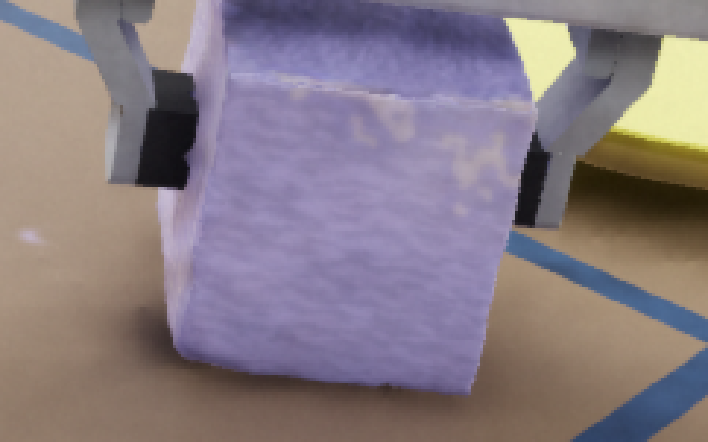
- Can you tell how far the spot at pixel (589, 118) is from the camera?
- 616 mm.
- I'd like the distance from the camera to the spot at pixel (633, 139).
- 684 mm.
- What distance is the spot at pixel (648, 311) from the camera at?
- 661 mm.
